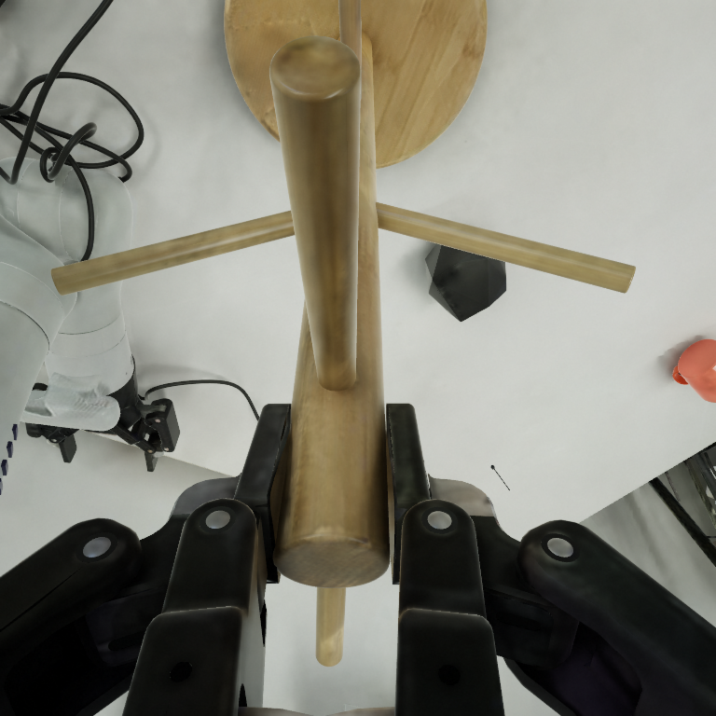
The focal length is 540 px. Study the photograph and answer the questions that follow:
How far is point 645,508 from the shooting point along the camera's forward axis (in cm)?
123.3

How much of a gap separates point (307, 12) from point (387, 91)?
2.67 inches

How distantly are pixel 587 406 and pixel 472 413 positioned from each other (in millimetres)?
133

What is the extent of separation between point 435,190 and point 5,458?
35.2 cm

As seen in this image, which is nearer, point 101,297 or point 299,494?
point 299,494

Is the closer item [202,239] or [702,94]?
[202,239]

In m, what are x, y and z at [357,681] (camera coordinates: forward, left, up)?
(0.641, 0.001, -0.381)

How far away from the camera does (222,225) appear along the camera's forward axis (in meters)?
0.46

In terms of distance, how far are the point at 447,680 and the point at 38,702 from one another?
68mm

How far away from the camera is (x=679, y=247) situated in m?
0.48

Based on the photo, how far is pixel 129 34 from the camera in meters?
0.36

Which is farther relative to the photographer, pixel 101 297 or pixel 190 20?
pixel 101 297

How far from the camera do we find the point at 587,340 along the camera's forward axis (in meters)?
0.56

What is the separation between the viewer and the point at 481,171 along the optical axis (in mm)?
432

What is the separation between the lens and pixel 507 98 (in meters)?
0.39

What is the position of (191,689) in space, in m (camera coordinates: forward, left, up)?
(0.061, 0.019, -0.037)

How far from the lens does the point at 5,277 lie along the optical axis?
32.7 centimetres
